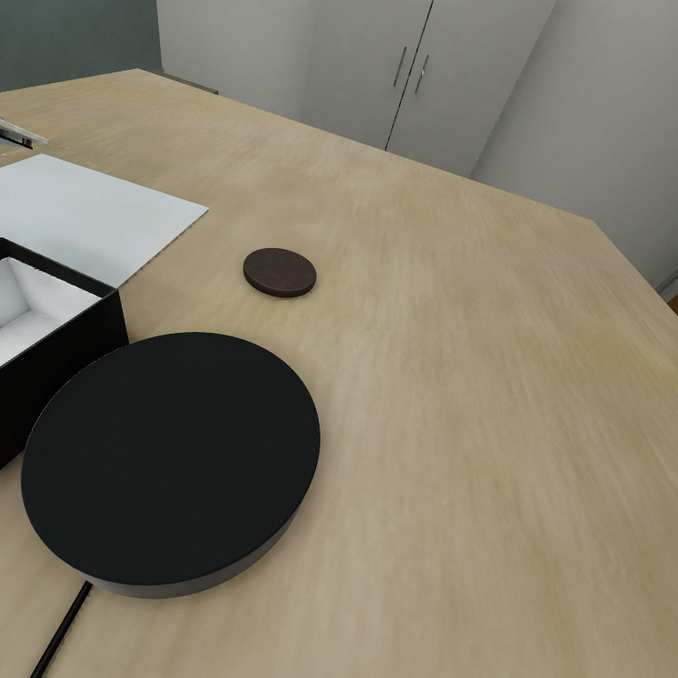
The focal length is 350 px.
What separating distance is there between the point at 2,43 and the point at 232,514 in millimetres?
1880

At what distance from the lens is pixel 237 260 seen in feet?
1.227

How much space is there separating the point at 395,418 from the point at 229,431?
0.136 m

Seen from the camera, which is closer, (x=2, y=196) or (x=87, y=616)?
(x=87, y=616)

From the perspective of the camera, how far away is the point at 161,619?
0.541 feet

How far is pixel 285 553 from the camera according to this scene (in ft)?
0.644

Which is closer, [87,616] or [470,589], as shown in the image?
[87,616]

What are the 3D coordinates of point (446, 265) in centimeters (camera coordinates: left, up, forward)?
(-15.0, 10.3, 48.6)

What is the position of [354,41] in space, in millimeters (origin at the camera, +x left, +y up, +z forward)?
(-66, 1273, 1482)

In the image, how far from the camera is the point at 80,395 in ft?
0.627

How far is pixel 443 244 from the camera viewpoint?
0.530 metres

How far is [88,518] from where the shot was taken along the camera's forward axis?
0.154 m

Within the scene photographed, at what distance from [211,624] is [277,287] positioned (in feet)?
0.845

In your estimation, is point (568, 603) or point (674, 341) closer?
point (568, 603)

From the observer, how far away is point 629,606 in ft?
0.732

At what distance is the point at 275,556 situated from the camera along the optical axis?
0.194m

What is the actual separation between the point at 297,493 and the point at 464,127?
190.0cm

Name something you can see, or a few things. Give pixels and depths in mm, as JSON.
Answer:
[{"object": "black cord", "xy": [48, 651], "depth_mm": 146}]
